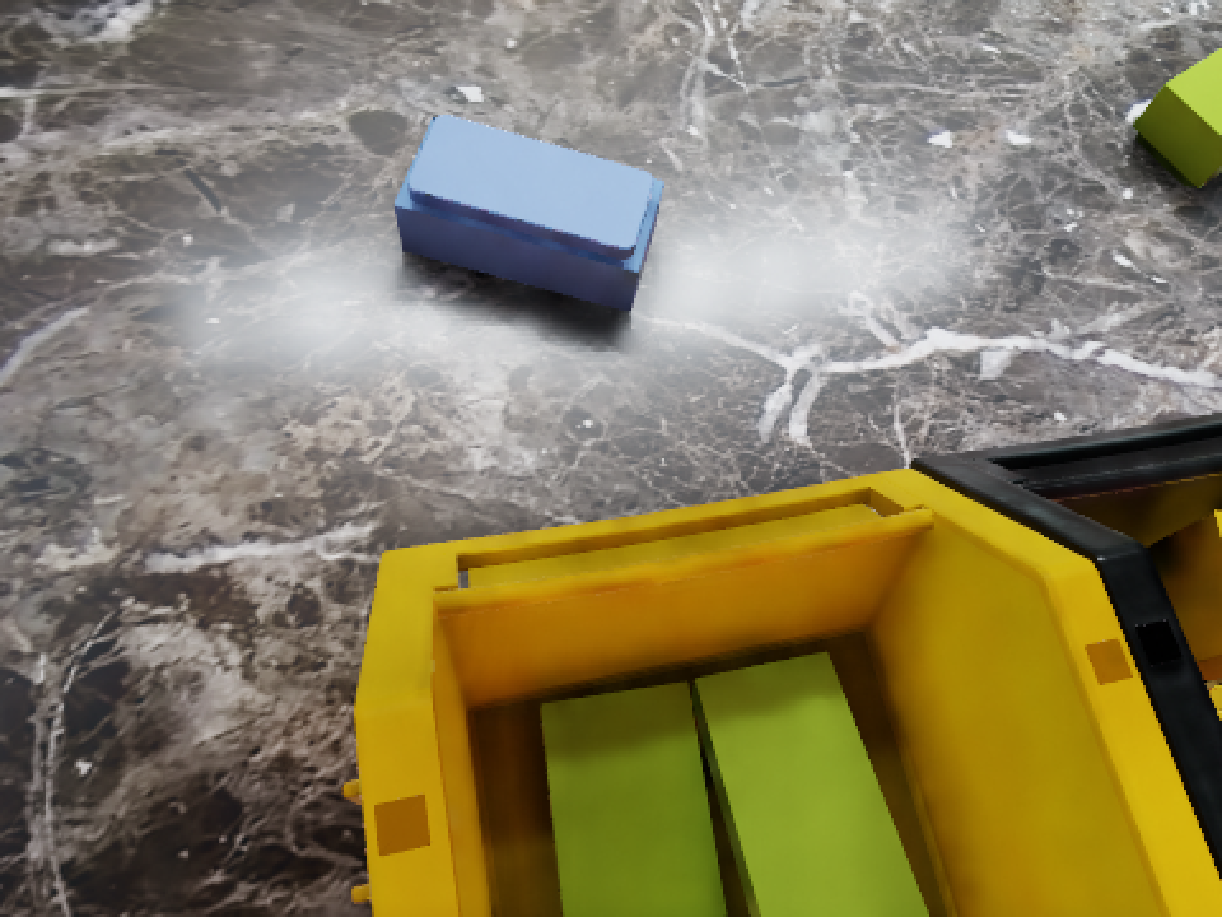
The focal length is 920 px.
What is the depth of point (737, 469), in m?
0.24
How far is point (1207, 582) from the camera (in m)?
0.21
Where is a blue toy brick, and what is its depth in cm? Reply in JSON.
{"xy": [467, 205], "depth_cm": 23.0}
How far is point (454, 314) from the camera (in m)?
0.24
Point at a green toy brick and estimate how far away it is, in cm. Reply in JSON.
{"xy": [770, 714], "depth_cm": 19.7}
